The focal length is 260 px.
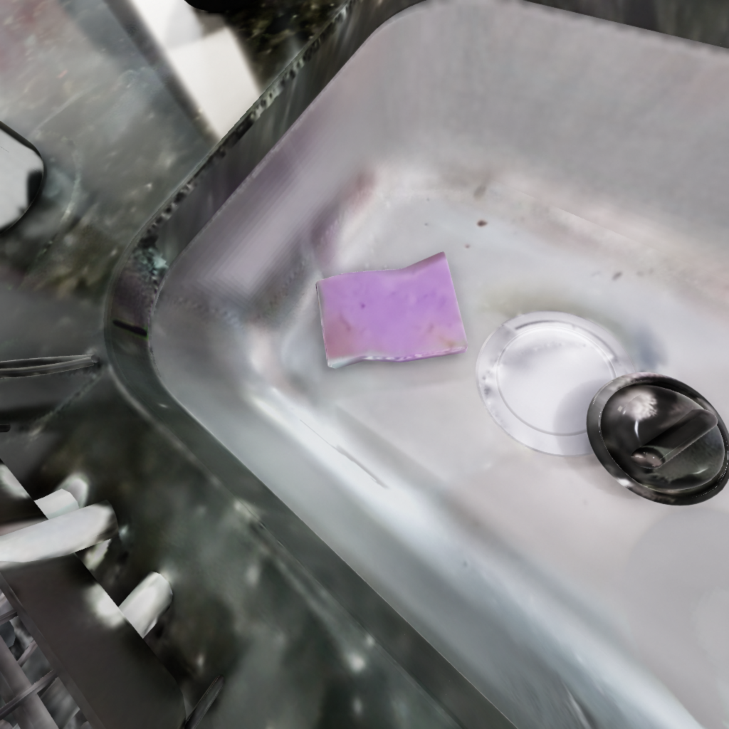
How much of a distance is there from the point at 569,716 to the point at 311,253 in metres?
0.279

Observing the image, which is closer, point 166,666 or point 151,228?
point 166,666

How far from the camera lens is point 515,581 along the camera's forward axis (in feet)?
0.508

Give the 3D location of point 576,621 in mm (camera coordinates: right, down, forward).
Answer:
(124, 151, 150)

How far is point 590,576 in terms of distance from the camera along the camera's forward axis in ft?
0.530

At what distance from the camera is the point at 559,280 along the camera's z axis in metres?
0.205

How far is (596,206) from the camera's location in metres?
0.191

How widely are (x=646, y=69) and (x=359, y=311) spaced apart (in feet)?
0.668

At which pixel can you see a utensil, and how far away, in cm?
(35, 540), 6.8 cm

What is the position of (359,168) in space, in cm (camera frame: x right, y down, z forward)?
(-0.4, -15.6, 20.3)

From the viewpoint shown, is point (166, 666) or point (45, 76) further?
point (45, 76)

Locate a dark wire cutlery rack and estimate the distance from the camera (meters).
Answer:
[60, 607], 0.062 meters

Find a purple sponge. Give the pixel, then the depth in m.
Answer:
[416, 324], 0.194 m

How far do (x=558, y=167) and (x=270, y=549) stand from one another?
0.952 feet

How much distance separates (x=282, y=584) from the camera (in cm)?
7.9

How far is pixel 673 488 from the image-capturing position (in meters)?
0.149

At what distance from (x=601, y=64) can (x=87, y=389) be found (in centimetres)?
30.7

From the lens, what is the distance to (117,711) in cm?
5.3

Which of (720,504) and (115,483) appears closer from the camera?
(115,483)

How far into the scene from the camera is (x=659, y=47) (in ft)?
0.423
